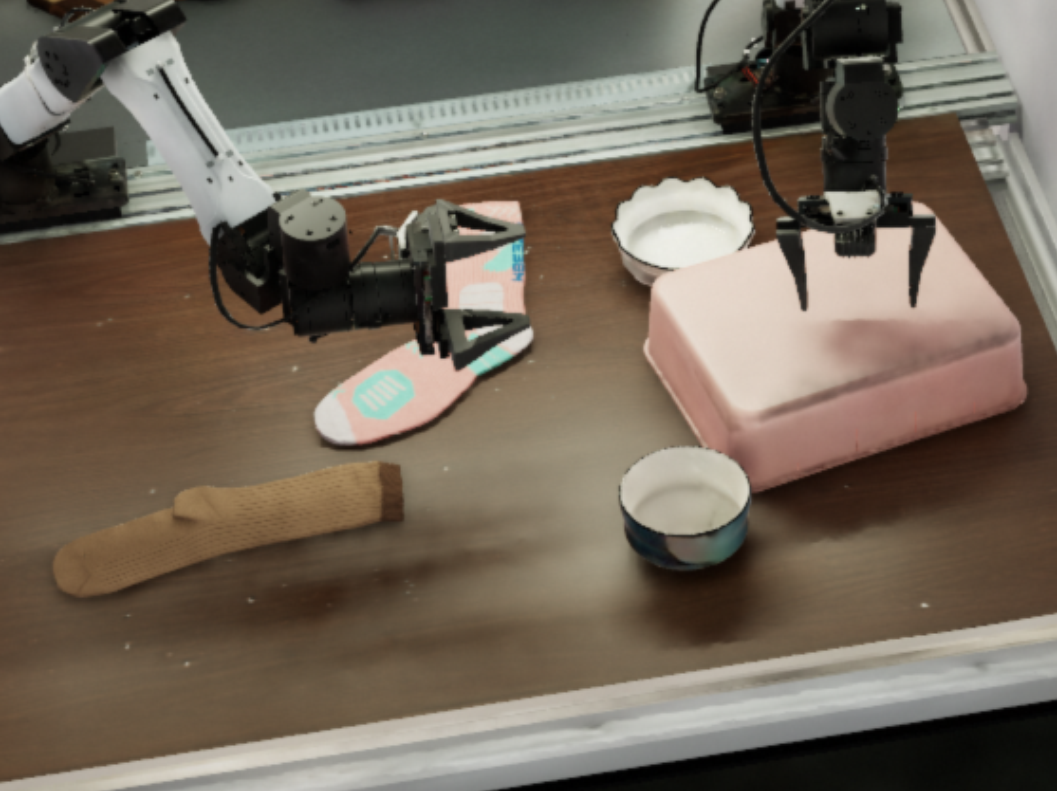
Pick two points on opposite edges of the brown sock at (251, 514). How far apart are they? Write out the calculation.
Actual size ~ 31.6 cm
Endpoints: (53, 564), (401, 478)
Size in pixels = sqrt((401 - 53)**2 + (564 - 478)**2) = 358 px
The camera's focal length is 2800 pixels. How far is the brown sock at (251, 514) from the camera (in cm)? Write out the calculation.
Distance from the camera = focal length * actual size / size in pixels = 2800 * 31.6 / 358 = 247.2 cm
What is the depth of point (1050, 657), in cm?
238.6
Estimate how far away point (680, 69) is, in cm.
297.2
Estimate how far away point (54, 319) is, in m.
2.713
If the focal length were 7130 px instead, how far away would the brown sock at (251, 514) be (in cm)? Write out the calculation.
Distance from the camera = focal length * actual size / size in pixels = 7130 * 31.6 / 358 = 629.4 cm
